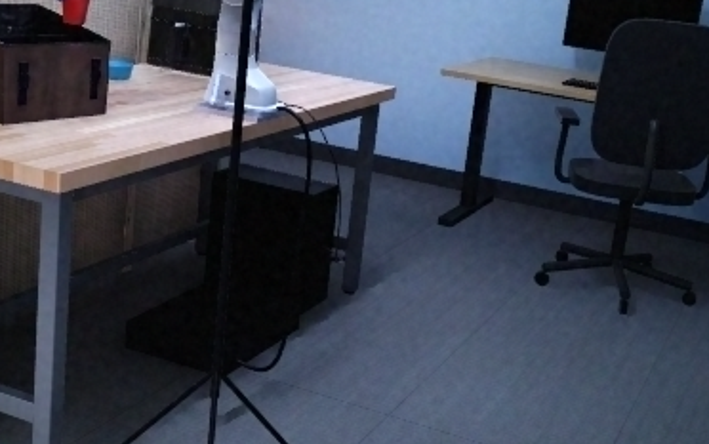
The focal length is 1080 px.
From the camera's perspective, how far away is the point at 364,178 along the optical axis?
3.88 m

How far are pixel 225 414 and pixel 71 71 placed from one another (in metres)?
1.01

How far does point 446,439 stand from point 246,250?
112.1 cm

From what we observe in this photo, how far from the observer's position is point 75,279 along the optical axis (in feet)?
10.87

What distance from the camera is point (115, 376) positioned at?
314.1cm

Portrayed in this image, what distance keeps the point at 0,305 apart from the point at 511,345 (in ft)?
5.51

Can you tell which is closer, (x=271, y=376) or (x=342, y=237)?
(x=271, y=376)

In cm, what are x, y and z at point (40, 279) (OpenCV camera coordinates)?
(-68.8, 12.5, 238.1)

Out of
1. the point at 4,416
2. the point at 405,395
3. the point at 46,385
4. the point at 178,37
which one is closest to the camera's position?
the point at 46,385

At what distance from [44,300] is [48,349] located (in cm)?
11.5

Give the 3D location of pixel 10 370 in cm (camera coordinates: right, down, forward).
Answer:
(-98.1, 42.4, 310.2)

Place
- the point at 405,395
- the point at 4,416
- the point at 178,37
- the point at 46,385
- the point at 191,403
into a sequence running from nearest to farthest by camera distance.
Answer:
the point at 46,385 → the point at 4,416 → the point at 191,403 → the point at 405,395 → the point at 178,37

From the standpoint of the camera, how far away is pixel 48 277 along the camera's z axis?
7.778 feet

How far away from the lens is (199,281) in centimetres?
397.9

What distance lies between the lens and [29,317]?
11.432ft

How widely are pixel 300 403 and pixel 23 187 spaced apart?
1111 mm

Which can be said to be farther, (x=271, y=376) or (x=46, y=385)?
(x=271, y=376)

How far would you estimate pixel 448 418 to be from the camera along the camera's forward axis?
3.12m

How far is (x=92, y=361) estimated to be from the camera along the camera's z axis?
322.3cm

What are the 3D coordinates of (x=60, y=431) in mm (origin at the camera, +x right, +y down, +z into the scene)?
(-676, 481, 2503)

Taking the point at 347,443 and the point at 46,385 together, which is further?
the point at 347,443

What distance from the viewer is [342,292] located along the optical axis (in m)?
4.03

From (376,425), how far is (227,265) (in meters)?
0.84
